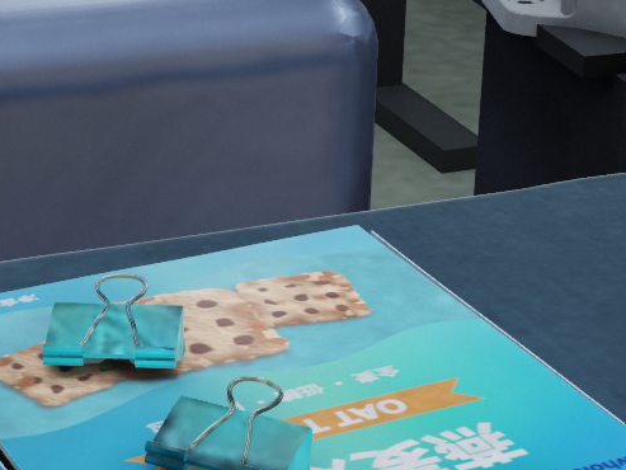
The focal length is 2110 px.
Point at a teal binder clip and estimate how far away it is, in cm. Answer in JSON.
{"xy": [258, 460], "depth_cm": 45.5}
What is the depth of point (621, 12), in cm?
89.2
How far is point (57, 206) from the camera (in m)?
0.872
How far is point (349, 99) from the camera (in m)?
0.899
